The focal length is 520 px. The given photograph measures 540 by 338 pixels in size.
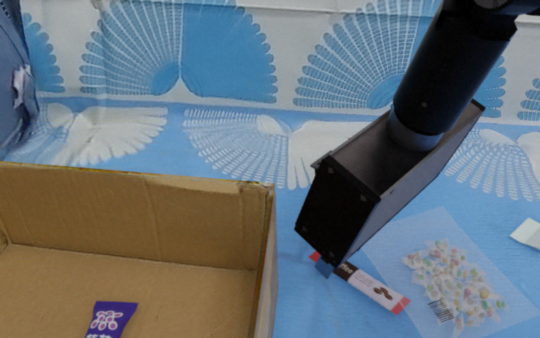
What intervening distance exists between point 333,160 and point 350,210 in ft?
0.112

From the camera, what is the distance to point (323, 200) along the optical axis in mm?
346

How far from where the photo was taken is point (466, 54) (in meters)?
0.282

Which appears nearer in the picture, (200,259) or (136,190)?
(136,190)

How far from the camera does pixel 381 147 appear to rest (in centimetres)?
34.2

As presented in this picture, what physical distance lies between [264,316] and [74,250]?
0.224 m

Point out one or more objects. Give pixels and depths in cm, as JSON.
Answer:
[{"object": "purple snack packet", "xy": [105, 324], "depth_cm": 41.2}]

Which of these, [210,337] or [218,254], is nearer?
[210,337]

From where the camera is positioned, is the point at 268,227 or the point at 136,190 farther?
the point at 136,190

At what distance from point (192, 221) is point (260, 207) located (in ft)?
0.209

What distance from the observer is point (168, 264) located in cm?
47.7

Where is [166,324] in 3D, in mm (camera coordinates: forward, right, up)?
(425, -84, -126)

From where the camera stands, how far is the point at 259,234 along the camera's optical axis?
0.436m

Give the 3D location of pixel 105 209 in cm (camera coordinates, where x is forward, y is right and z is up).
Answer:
(44.9, -14.1, -3.5)

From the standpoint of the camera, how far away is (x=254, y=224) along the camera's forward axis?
43.0cm

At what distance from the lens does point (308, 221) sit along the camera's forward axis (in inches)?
14.55

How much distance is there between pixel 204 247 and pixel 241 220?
0.051m

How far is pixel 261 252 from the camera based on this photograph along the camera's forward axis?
34.7cm
